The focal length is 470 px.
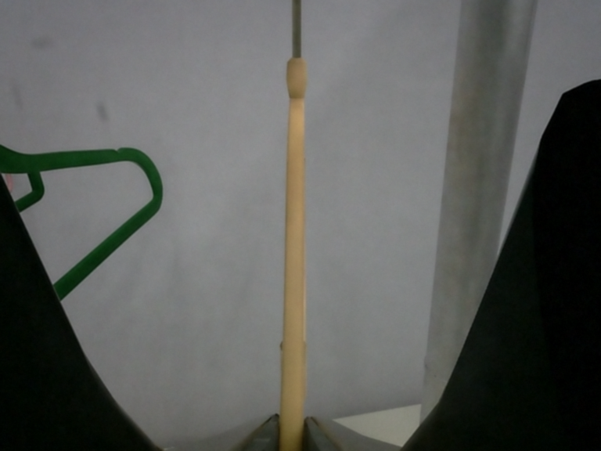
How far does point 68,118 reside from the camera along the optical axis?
428 mm

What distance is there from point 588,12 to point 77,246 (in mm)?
570

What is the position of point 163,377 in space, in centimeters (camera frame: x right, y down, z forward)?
(-16.4, 18.3, 57.1)

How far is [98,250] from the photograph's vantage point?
1.095ft

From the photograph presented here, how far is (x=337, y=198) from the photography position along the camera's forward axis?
516 millimetres

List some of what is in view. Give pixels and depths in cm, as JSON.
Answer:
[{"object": "green hanger", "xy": [66, 283], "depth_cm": 30.4}, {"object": "yellow hanger", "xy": [296, 134], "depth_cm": 14.3}]

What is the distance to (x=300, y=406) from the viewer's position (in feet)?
0.339

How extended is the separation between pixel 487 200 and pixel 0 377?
162mm

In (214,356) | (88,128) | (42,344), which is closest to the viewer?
(42,344)

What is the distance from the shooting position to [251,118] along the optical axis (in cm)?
46.1

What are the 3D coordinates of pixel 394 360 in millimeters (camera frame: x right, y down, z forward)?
(126, 180, 634)

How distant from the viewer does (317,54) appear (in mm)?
448

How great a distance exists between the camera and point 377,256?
0.558m

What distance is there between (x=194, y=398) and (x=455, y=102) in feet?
1.772

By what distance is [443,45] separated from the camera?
0.468 metres

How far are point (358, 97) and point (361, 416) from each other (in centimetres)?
40.7

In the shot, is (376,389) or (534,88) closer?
(534,88)

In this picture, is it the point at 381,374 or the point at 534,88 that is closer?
the point at 534,88
